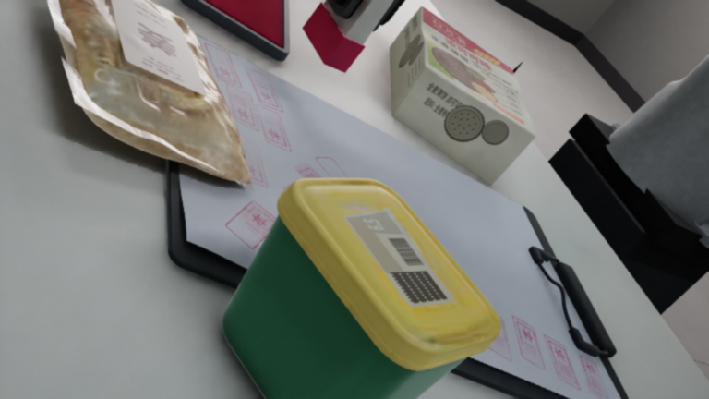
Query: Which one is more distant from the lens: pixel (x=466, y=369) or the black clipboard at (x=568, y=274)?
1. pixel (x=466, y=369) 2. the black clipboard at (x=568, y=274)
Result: 2
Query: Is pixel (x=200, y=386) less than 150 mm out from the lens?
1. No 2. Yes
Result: 1
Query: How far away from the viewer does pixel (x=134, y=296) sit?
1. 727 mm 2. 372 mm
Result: 2
